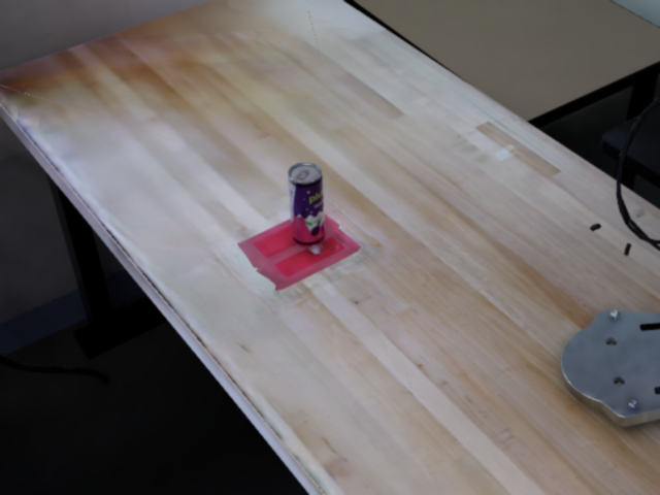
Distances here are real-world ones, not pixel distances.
(1) what is distance between the point at (486, 254) and the point at (240, 396)
Solution: ~0.45 metres
(2) Report the depth value at the point at (132, 400).
Solution: It's roughly 2.29 metres from the lens.
(3) Which object, the point at (147, 428) or the soda can at (312, 212), has more distance to the camera?
Solution: The point at (147, 428) is the more distant one.
(4) Checking: how far is the point at (378, 381) from my camera right now?
Solution: Approximately 1.37 metres.
